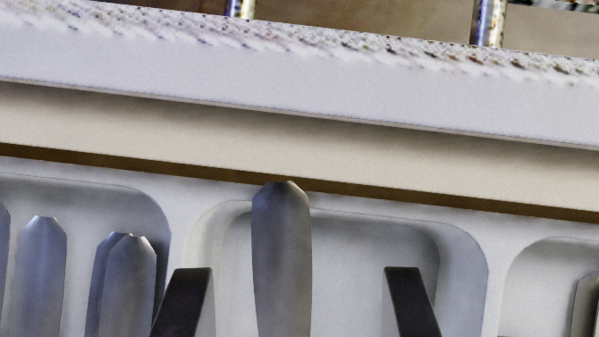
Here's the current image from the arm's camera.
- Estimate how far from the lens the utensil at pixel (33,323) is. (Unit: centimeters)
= 28.4
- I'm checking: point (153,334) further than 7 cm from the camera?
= Yes
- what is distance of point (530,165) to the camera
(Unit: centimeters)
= 20.2
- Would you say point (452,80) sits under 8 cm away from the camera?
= No
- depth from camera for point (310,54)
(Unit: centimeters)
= 17.9
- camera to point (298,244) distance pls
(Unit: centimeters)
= 23.4
